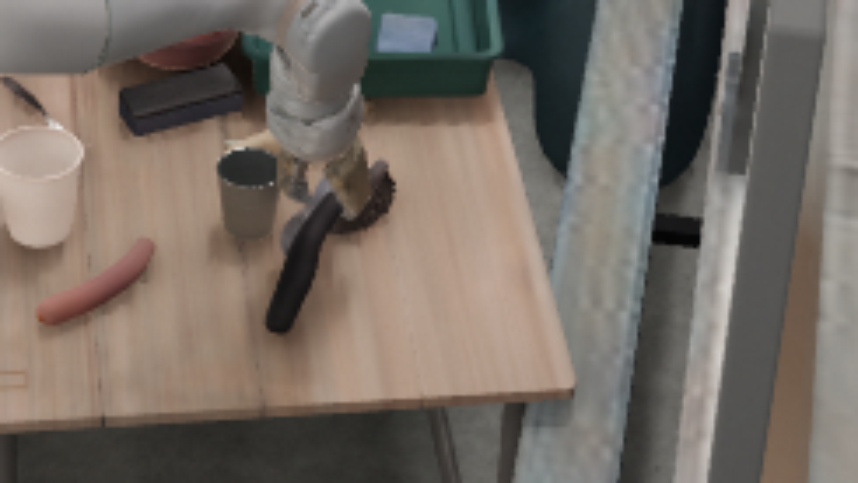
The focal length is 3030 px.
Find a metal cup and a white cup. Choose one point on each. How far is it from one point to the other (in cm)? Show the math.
Metal cup: at (243, 187), depth ≈ 297.1 cm
White cup: at (47, 152), depth ≈ 300.8 cm
Offset across the image ≈ 20.0 cm
Depth offset = 300.8 - 297.1 = 3.7 cm
Total distance = √(offset across the image² + depth offset²) = √(20.0² + 3.7²) = 20.3 cm
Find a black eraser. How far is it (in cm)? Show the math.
Pixel: (187, 92)
Edges: (119, 115), (240, 85)
Apparent span = √((240 - 119)² + (115 - 85)²) = 125 px
True span ≈ 13.2 cm
Distance = focal length × true span / apparent span = 3030 × 13.2 / 125 = 320.0 cm
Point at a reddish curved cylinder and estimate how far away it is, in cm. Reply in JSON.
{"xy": [134, 260], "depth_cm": 294.7}
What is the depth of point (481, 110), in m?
3.22
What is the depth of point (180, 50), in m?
3.19
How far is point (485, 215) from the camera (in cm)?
307.2
